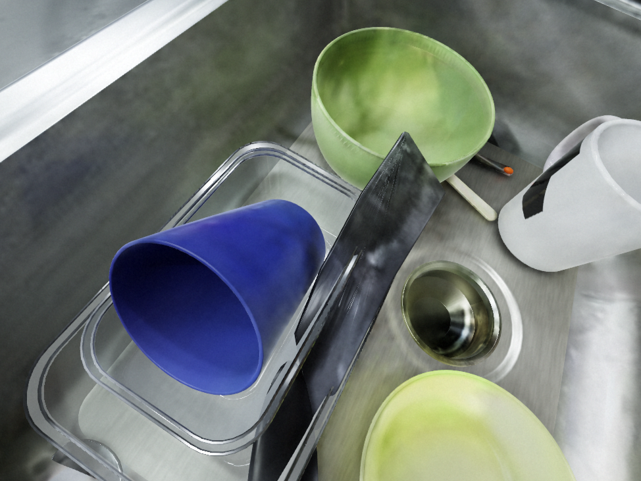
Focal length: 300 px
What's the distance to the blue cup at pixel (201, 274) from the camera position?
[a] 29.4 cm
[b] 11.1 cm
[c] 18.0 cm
[c]
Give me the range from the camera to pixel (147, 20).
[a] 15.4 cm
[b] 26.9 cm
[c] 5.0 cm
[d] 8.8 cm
[a]
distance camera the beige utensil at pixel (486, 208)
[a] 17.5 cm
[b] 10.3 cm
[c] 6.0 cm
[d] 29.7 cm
[d]
